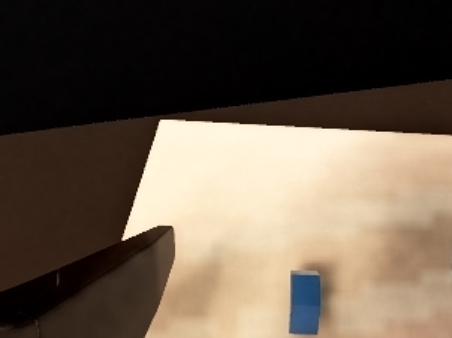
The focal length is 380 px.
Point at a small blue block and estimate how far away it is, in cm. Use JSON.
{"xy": [309, 313], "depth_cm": 12.3}
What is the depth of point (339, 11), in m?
0.613
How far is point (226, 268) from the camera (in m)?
0.154
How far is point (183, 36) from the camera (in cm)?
59.6
